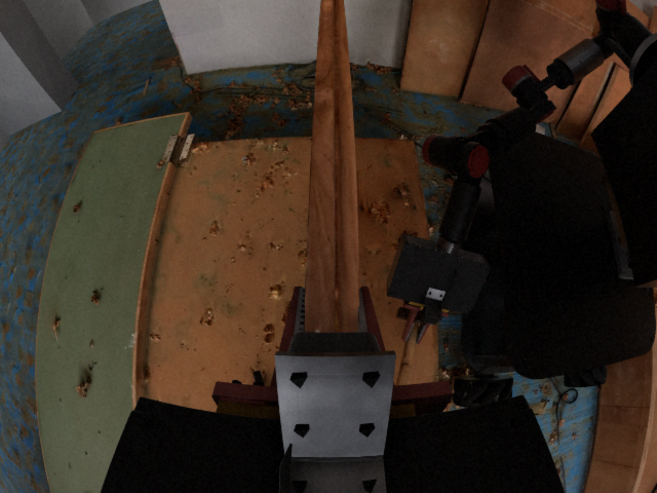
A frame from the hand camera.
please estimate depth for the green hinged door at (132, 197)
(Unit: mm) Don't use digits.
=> five hundred ninety-one millimetres
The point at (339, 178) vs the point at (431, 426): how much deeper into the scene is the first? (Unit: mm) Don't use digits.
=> ninety-three millimetres
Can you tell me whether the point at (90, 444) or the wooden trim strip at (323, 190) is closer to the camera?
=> the wooden trim strip at (323, 190)
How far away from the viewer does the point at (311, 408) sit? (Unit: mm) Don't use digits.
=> sixty millimetres
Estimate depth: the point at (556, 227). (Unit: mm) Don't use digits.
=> four hundred forty-five millimetres
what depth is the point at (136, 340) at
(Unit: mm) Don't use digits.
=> four hundred eighty-one millimetres
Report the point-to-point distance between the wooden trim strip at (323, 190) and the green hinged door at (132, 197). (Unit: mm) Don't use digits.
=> six hundred sixty-eight millimetres
